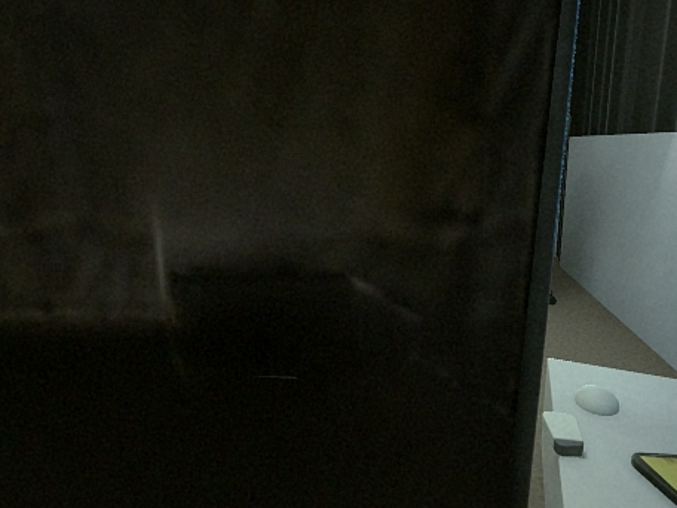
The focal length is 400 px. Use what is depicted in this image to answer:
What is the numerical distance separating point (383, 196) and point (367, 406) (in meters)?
0.169

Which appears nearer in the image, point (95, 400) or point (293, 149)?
point (293, 149)

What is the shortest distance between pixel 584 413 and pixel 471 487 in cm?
84.7

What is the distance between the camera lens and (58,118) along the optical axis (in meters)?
0.325

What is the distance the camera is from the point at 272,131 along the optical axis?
293 millimetres

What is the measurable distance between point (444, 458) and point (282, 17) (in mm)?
365

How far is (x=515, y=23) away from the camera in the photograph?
25.4cm

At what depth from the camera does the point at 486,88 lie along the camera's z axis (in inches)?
10.26

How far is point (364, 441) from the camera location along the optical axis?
33.7cm

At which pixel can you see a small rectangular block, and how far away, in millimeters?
(561, 434), 898 millimeters

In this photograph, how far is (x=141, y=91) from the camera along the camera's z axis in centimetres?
30.8

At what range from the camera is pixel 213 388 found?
0.353 metres

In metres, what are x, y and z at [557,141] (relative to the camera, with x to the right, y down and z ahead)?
(0.157, -0.080, 0.283)

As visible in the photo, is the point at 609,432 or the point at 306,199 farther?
the point at 609,432

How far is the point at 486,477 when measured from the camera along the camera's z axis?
1.145ft

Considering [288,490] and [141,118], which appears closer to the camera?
[141,118]

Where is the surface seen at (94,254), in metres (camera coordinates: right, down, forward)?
(-0.205, 0.001, 0.346)

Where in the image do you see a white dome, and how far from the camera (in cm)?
(602, 398), 99.9 cm

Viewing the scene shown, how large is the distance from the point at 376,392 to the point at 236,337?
11.8cm
